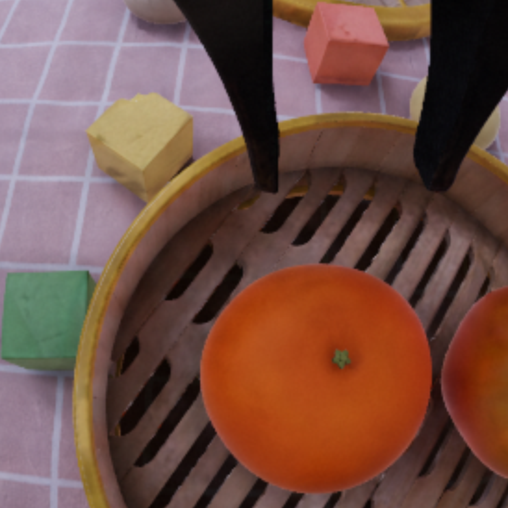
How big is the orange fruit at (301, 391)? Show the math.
Real size: about 7.1 cm
Opposite edges: (236, 457), (400, 293)
Size in the image = sqrt((400 - 236)^2 + (457 - 293)^2) = 232 px
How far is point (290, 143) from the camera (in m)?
0.189
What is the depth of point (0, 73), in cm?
23.2
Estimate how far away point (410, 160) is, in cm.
21.0
